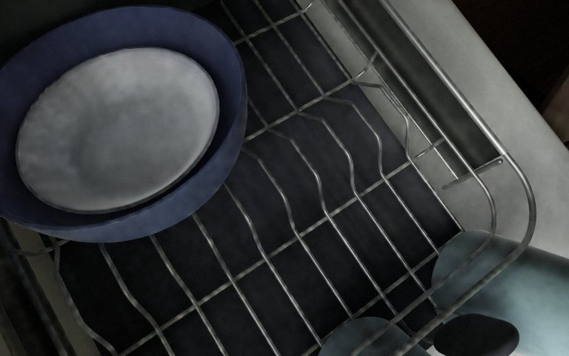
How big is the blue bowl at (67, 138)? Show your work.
Actual size ≈ 13.6 cm
Edges: (21, 178), (213, 82)
Size in pixels = √((213 − 21)² + (178 − 82)²) = 215 px
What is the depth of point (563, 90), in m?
0.557
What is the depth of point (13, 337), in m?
0.197
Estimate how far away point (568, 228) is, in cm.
40.2
